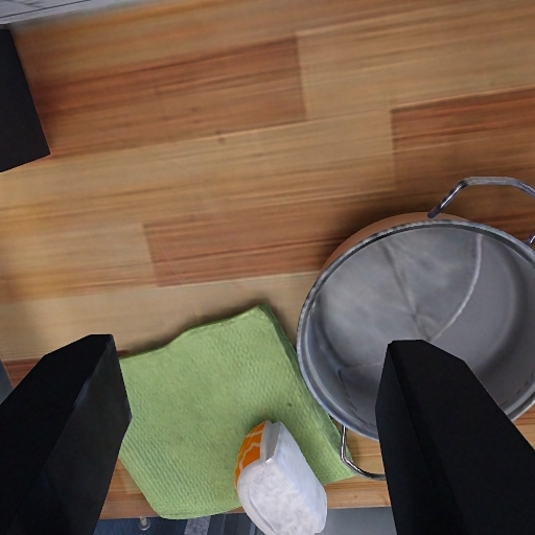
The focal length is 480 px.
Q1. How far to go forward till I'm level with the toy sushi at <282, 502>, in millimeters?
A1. 47 mm.

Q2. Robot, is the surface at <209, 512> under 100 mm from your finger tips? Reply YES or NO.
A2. NO.

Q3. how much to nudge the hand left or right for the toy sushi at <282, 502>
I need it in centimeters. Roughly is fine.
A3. 1 cm to the right.

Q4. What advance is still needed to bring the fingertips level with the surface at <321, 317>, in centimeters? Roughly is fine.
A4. 9 cm.

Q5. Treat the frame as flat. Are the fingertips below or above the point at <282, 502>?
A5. Above.

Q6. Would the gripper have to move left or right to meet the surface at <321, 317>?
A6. Right.

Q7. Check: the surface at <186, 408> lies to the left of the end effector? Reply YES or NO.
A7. YES.

